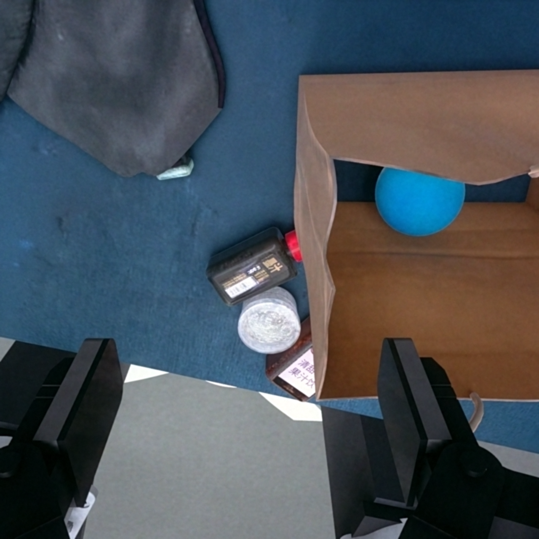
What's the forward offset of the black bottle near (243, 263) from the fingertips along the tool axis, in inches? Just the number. 10.5
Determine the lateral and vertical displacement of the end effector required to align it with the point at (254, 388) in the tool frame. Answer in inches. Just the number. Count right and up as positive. [-0.4, -11.4]
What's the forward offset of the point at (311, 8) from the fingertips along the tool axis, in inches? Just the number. 11.9
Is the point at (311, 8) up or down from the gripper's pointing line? up
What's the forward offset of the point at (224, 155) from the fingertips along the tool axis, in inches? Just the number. 11.8
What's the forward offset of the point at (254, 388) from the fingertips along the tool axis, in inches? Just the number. 11.7
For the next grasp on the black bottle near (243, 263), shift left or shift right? left
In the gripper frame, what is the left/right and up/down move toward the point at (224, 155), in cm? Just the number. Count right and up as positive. [-3.2, -3.5]
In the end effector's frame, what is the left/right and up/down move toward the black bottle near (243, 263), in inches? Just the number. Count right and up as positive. [-0.7, -4.7]
